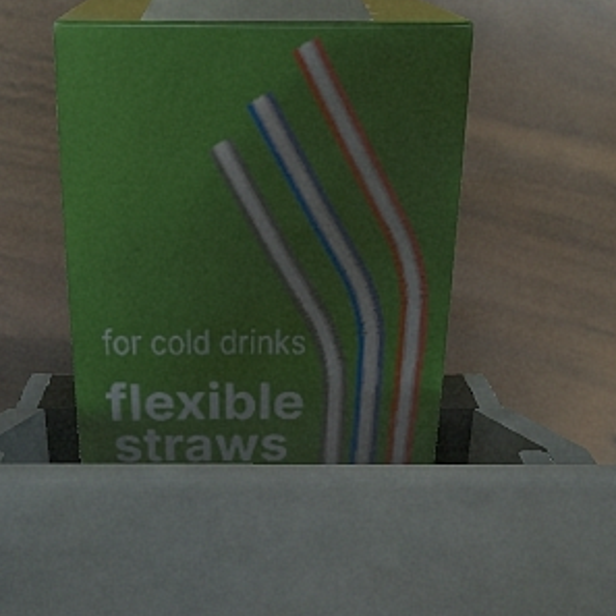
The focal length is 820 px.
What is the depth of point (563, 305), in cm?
23.8
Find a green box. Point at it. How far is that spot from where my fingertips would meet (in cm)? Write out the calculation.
Where the fingertips would meet: pixel (256, 397), depth ≈ 19.5 cm
Green box: pixel (268, 237), depth ≈ 15.9 cm
Forward = object depth - fingertip depth = 15.9 - 19.5 = -3.6 cm
Right of the fingertips ≈ 0.1 cm
Down from the fingertips ≈ -3.8 cm
Distance = sqrt(forward^2 + right^2 + down^2) = sqrt((-3.6)^2 + 0.1^2 + (-3.8)^2) = 5.2 cm
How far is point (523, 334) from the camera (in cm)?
24.1
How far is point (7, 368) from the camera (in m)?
0.244
